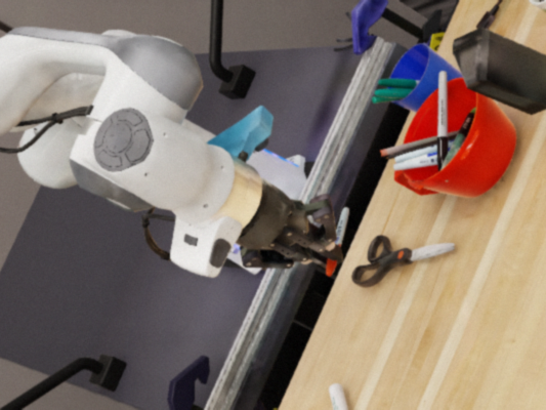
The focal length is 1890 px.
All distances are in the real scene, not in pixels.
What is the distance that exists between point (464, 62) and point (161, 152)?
38.3 centimetres

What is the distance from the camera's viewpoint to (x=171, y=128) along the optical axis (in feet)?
6.295

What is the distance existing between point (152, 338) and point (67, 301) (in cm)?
40.2

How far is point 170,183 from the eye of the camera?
75.56 inches

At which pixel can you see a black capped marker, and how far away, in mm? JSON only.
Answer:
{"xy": [444, 109], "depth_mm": 2236}

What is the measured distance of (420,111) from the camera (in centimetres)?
228.0

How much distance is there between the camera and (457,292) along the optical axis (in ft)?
7.170

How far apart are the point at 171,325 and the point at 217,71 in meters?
0.433

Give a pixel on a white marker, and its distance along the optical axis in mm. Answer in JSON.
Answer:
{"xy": [400, 158], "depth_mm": 2252}

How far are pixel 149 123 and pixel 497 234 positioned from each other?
18.93 inches

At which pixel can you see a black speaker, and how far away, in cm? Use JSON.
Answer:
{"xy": [484, 54], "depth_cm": 205.5}

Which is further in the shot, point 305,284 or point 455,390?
point 305,284

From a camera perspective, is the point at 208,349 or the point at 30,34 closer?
the point at 30,34

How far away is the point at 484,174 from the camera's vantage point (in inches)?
86.30

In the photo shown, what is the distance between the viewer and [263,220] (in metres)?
2.016

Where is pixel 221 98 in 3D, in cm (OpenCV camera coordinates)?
(-8.5, -17.6, 313.5)

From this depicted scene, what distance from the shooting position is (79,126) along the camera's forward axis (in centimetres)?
254.8

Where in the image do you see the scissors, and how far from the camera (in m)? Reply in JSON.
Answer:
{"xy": [394, 259], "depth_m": 2.307}

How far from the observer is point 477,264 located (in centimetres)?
217.6

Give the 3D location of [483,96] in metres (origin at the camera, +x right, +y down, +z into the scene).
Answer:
(0.243, -0.125, 2.187)
